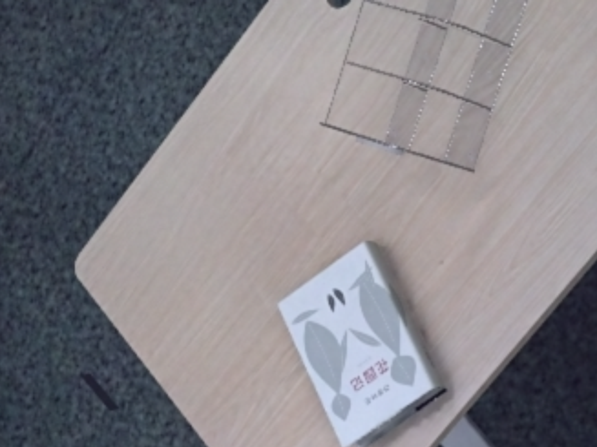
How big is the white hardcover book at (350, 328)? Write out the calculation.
Actual span ≈ 21.5 cm
Edges: (323, 270), (397, 424)
Span in pixels = √((397 − 323)² + (424 − 270)²) = 171 px
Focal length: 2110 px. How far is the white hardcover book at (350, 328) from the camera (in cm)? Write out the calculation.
Depth = focal length × actual span ÷ span in pixels = 2110 × 21.5 ÷ 171 = 265.3 cm
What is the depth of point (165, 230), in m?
2.821
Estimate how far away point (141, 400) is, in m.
3.648
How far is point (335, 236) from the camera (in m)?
2.663
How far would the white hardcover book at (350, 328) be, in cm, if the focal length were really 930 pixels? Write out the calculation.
Depth = focal length × actual span ÷ span in pixels = 930 × 21.5 ÷ 171 = 116.9 cm
